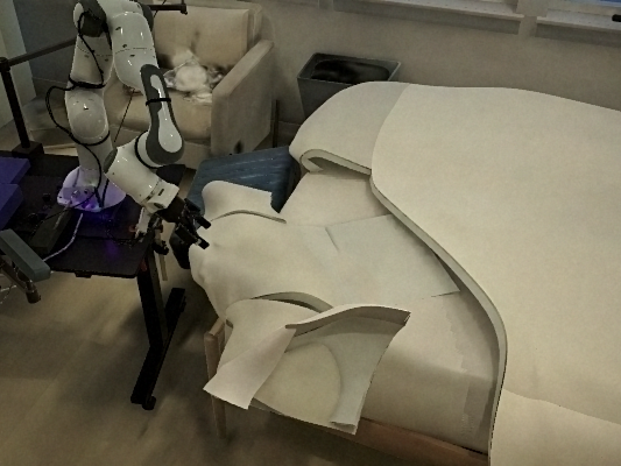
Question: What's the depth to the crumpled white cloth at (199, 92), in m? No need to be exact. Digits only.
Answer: 3.5

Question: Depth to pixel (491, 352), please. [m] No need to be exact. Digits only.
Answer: 2.0

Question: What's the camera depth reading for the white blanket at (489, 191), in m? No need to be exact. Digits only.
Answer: 2.5

